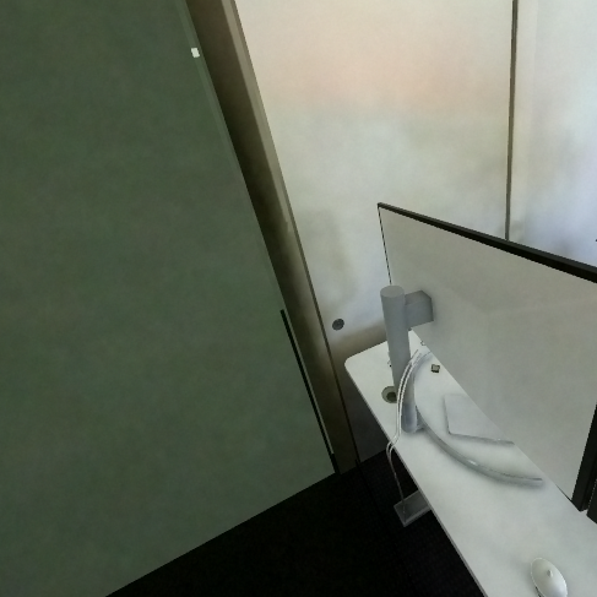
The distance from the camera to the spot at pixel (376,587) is 114.5 centimeters.
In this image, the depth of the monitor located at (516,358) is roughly 33.9 centimeters.
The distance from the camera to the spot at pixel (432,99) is 84.4 centimeters.
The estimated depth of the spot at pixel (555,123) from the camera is 96.9 centimeters.
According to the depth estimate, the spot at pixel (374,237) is 101.4 centimeters from the camera.
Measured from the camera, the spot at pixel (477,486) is 57.0 centimeters away.
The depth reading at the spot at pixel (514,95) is 88.0 centimeters.
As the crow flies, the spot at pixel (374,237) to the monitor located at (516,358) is 75.8 centimeters.
